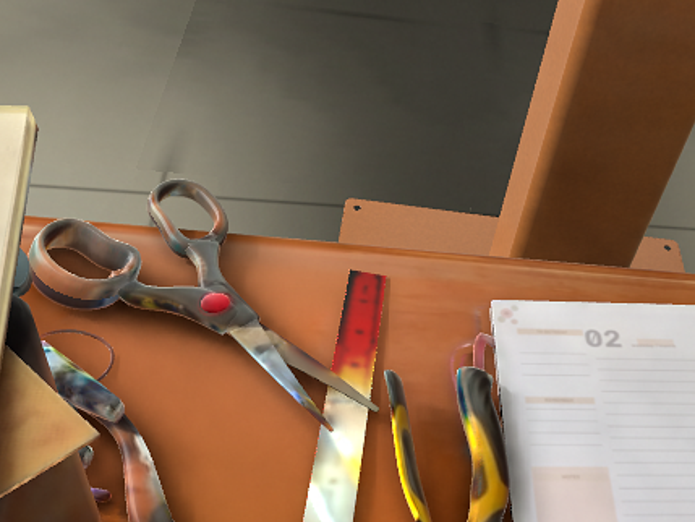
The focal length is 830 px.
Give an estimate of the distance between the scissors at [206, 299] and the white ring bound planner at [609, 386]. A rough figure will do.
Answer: Measured in 3D, the distance from the scissors at [206, 299] to the white ring bound planner at [609, 386] is 24 cm.
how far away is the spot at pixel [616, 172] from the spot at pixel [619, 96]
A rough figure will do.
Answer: The direct distance between the spot at pixel [619, 96] and the spot at pixel [616, 172] works out to 9 cm.
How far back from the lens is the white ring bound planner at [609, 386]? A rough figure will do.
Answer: As far as I can tell, the white ring bound planner at [609, 386] is 48 cm from the camera.
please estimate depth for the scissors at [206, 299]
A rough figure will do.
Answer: The picture puts the scissors at [206, 299] at a depth of 50 cm.
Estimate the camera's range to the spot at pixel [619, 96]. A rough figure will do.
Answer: The depth of the spot at pixel [619, 96] is 75 cm.
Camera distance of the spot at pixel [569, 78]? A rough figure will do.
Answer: The camera sees the spot at pixel [569, 78] at a depth of 74 cm.
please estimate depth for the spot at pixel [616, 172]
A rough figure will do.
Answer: The camera is separated from the spot at pixel [616, 172] by 81 cm.
